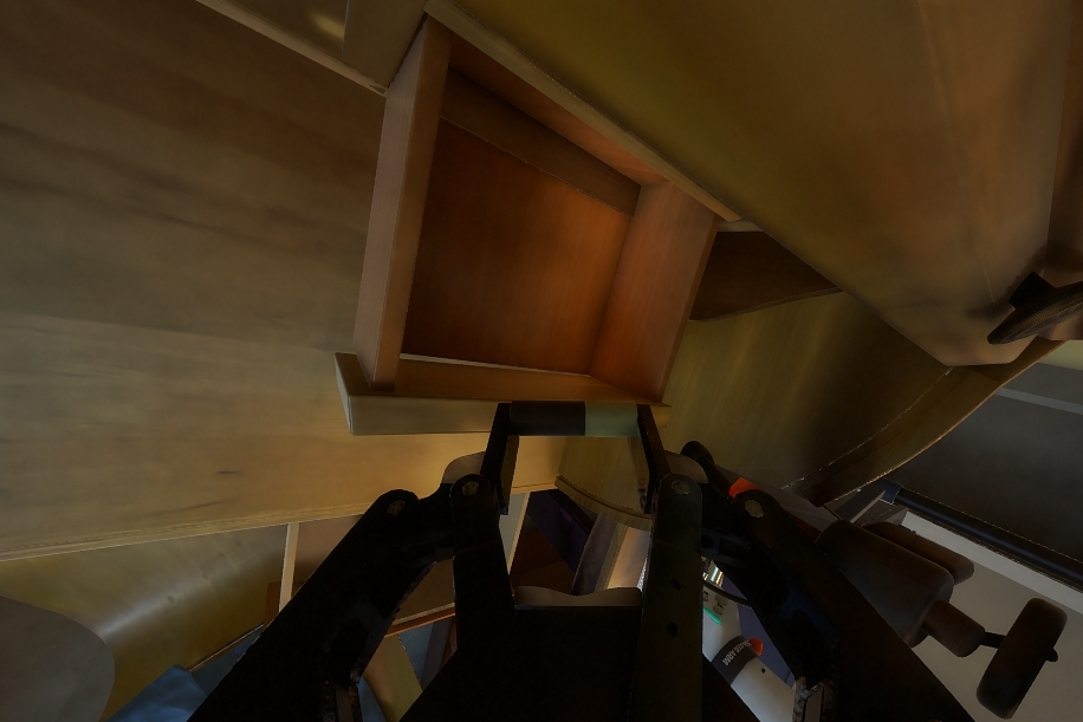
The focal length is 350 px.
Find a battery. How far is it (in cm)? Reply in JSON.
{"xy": [621, 414], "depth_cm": 13.2}
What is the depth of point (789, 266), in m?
0.298
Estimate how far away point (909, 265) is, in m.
0.083
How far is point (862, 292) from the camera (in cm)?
10.2
